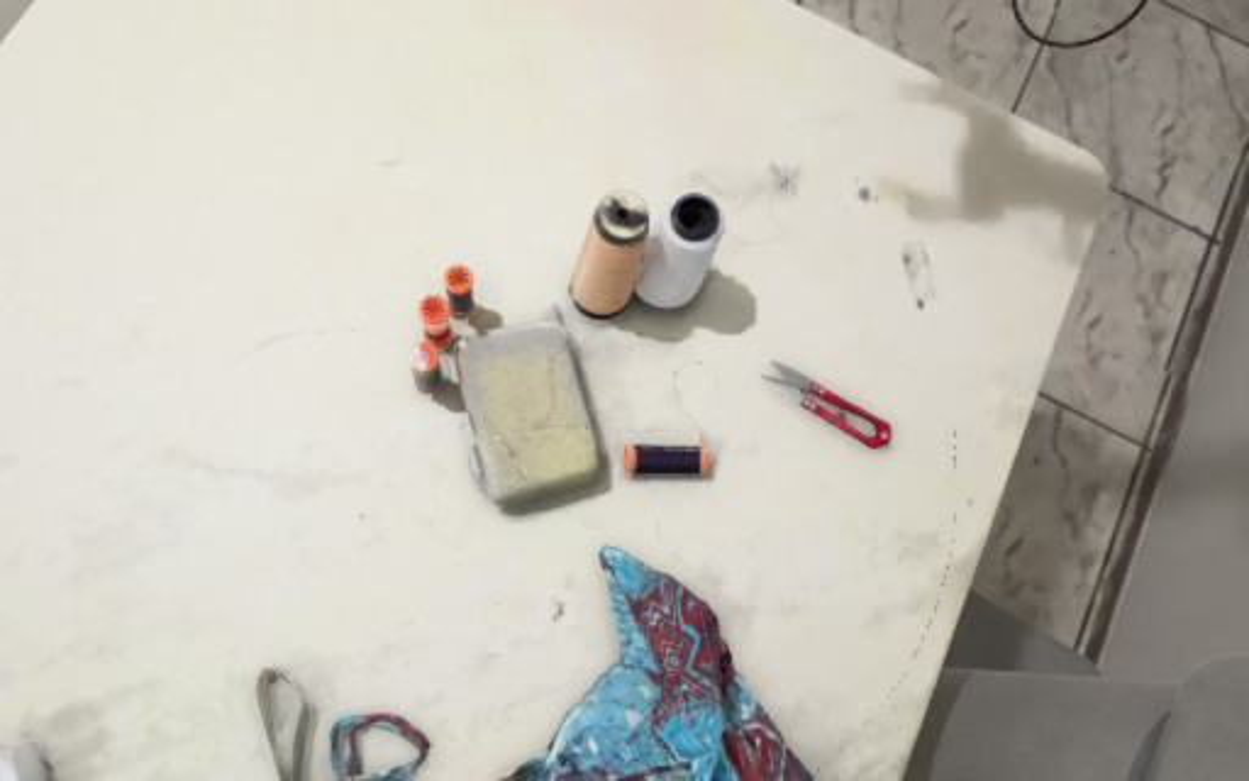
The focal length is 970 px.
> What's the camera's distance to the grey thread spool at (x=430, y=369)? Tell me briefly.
Approximately 62.0 cm.
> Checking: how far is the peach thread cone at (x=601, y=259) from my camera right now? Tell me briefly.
61.7 cm.
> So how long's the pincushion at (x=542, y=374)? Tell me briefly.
Looks like 11.7 cm.
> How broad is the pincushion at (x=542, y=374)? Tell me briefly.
About 7.7 cm across.
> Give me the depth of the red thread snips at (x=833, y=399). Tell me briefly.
Close to 70.7 cm.
